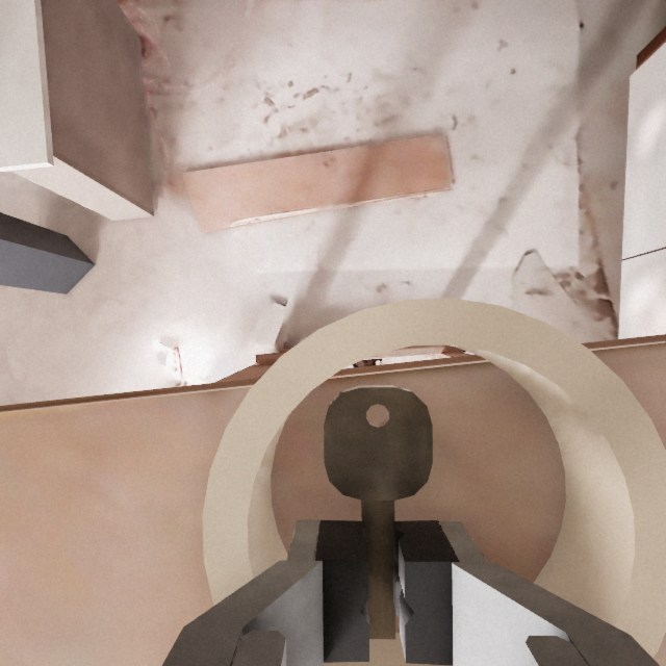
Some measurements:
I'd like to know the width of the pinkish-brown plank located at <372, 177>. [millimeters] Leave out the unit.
189
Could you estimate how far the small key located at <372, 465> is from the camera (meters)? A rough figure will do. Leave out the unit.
0.08
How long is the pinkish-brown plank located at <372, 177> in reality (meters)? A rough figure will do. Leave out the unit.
0.84
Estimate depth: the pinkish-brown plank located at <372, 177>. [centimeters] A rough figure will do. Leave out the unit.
117
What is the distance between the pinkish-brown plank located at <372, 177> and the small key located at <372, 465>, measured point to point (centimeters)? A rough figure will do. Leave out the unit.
122
